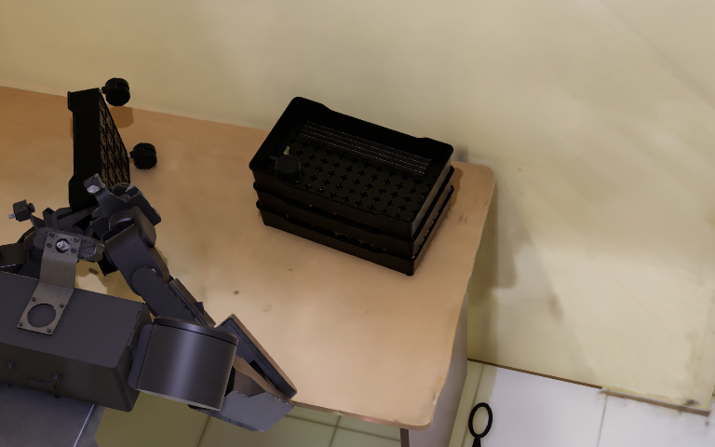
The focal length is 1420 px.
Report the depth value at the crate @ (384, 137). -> 2.62 m.
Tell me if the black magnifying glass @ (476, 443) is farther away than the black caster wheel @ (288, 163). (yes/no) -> Yes.
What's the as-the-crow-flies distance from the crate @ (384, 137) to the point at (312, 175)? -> 0.15 m.
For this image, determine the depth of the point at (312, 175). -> 2.60 m.
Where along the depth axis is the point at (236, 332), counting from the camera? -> 2.25 m.
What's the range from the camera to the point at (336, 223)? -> 2.56 m.
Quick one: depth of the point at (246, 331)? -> 2.28 m.
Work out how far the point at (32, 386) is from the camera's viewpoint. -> 2.00 m.
